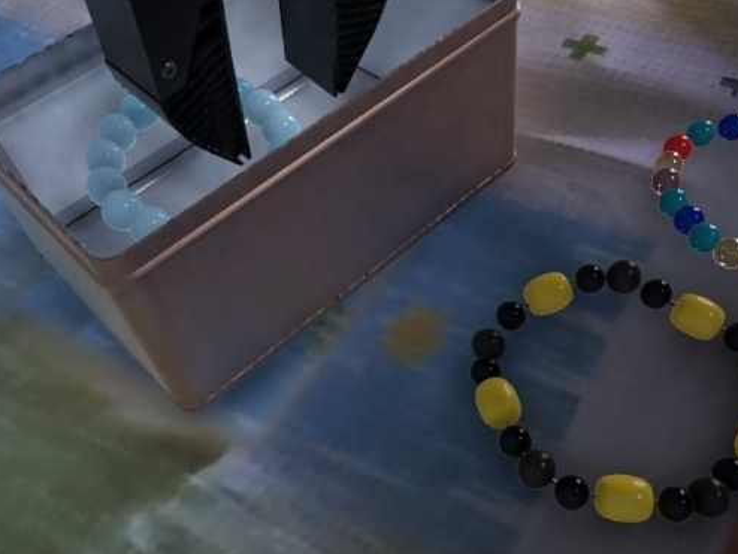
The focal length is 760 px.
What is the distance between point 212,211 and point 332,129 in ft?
0.129

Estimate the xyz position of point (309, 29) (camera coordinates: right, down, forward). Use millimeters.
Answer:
(-18, -77, 238)

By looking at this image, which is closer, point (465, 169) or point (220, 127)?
point (220, 127)

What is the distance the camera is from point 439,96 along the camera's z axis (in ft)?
0.735

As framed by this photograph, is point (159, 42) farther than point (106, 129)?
No

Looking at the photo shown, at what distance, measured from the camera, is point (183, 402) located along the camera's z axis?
0.218 meters

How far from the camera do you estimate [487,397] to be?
0.204 m

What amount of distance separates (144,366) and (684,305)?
0.521 ft

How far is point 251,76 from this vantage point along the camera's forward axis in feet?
0.997

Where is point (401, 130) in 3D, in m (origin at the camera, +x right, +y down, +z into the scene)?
(0.009, -0.042, 0.220)

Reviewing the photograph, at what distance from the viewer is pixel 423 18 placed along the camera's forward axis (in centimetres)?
27.1

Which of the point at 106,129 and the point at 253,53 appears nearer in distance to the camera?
the point at 106,129

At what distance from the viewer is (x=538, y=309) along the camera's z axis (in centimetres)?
22.1

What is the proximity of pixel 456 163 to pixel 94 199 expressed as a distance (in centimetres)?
11.4

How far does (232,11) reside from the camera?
0.928ft

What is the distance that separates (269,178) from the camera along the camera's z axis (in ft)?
0.634

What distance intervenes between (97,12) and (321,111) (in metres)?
0.126
